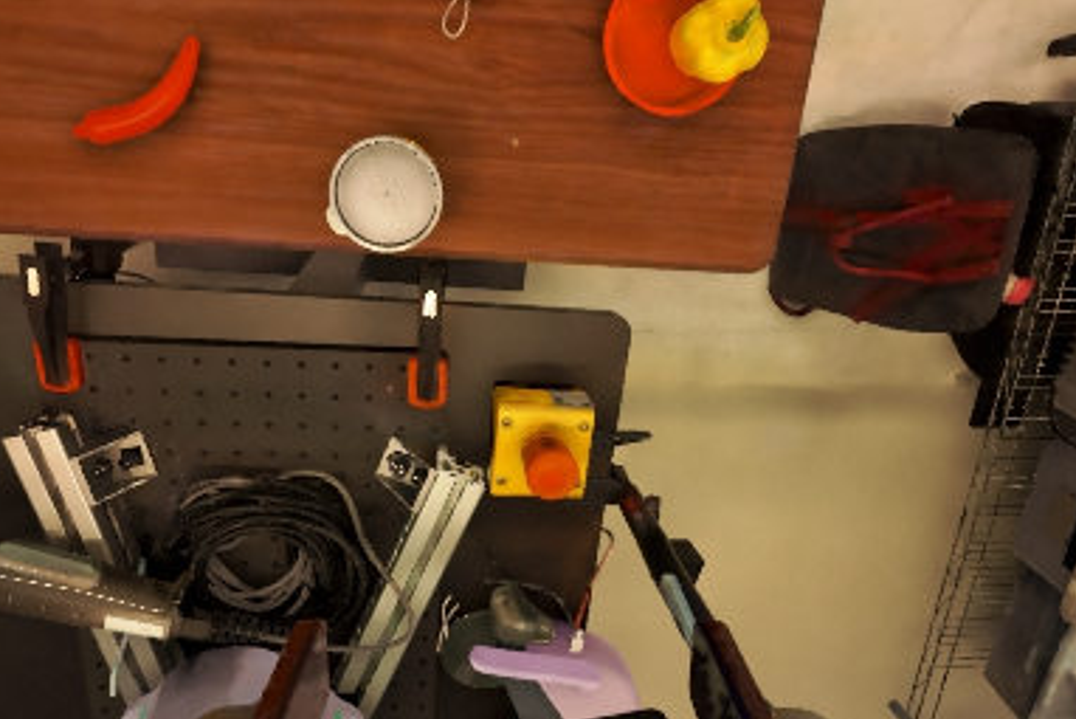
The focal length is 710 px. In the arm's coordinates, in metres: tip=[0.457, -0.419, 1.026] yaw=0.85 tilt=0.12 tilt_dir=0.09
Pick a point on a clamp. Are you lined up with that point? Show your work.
Clamp: pixel (435, 393)
Where the gripper would land: (443, 197)
Gap right in the image ≈ -0.020 m
Gap up in the image ≈ -0.075 m
Image right, in the arm's axes = (cos(yaw), sin(yaw)) = (cos(0.85), sin(0.85)) = (0.660, 0.751)
Image up, in the arm's axes = (-sin(yaw), cos(yaw)) = (-0.751, 0.660)
Move = gap right × image right + gap up × image up = -0.020 × (0.660, 0.751) + (-0.075) × (-0.751, 0.660) = (0.043, -0.065) m
Target = tip + move = (0.457, -0.419) + (0.043, -0.065) = (0.500, -0.484) m
Length of the move = √(0.043² + (-0.065)²) = 0.078 m
Lined up (within 0.02 m)? 0.078 ≥ 0.02, so no
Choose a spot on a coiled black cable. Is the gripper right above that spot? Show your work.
Coiled black cable: pixel (328, 517)
Where the gripper would land: (443, 197)
Gap right in the image ≈ -0.108 m
Gap up in the image ≈ -0.177 m
Image right, in the arm's axes = (cos(yaw), sin(yaw)) = (cos(0.85), sin(0.85)) = (0.660, 0.751)
Image up, in the arm's axes = (-sin(yaw), cos(yaw)) = (-0.751, 0.660)
Move = gap right × image right + gap up × image up = -0.108 × (0.660, 0.751) + (-0.177) × (-0.751, 0.660) = (0.062, -0.198) m
Target = tip + move = (0.457, -0.419) + (0.062, -0.198) = (0.519, -0.617) m
Length of the move = √(0.062² + (-0.198)²) = 0.207 m
Lined up (within 0.02 m)? 0.207 ≥ 0.02, so no
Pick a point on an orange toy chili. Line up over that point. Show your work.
Orange toy chili: pixel (178, 80)
Where the gripper would land: (443, 197)
Gap right in the image ≈ -0.164 m
Gap up in the image ≈ 0.143 m
Image right, in the arm's axes = (cos(yaw), sin(yaw)) = (cos(0.85), sin(0.85)) = (0.660, 0.751)
Image up, in the arm's axes = (-sin(yaw), cos(yaw)) = (-0.751, 0.660)
Move = gap right × image right + gap up × image up = -0.164 × (0.660, 0.751) + 0.143 × (-0.751, 0.660) = (-0.216, -0.029) m
Target = tip + move = (0.457, -0.419) + (-0.216, -0.029) = (0.241, -0.448) m
Length of the move = √((-0.216)² + (-0.029)²) = 0.218 m
Lined up before the move (within 0.02 m)? 0.218 ≥ 0.02, so no
